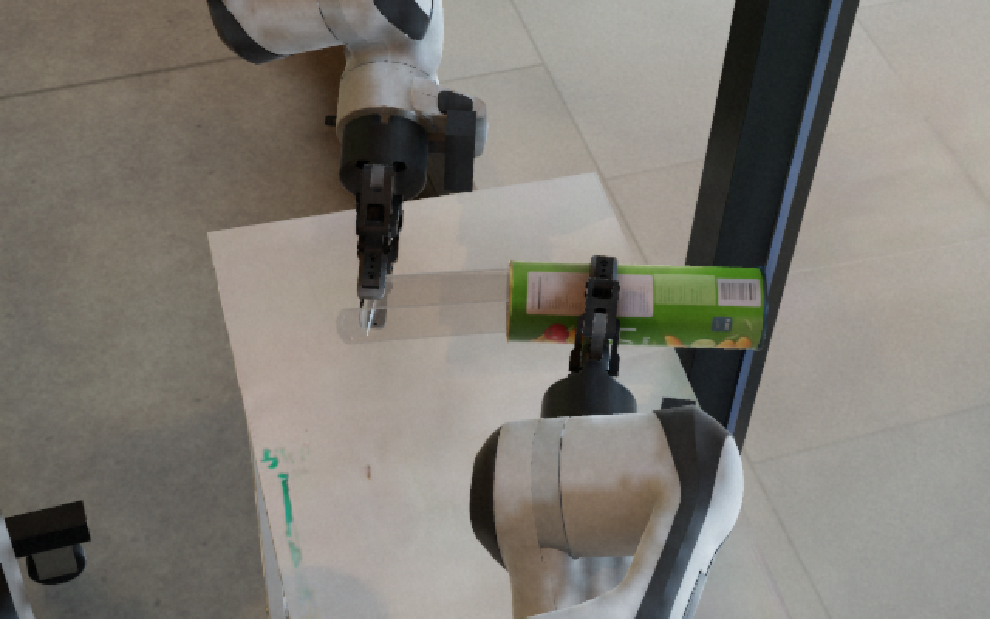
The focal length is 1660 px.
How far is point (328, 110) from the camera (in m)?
2.844
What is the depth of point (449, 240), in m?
1.632
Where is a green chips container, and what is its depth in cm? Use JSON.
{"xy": [718, 302], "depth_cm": 133.7}
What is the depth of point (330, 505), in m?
1.419
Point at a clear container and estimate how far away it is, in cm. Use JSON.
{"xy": [407, 294], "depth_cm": 134.3}
